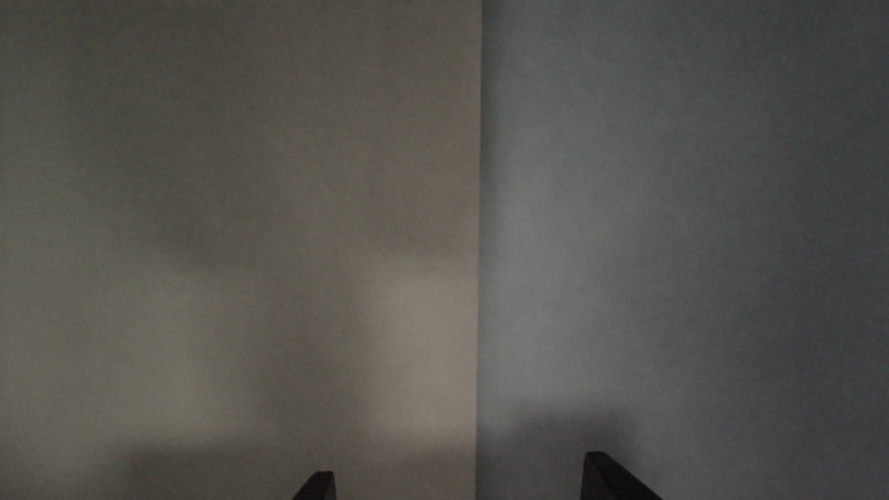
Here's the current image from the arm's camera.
Between the spot at <236, 449> and the spot at <96, 227>, the end effector is closest to the spot at <236, 449>.
Getting the TCP in line with the spot at <68, 60> takes 0.051 m to the left and 0.065 m up.
Measured along the approach axis, the fingertips are short of the spot at <68, 60> by 0.011 m.
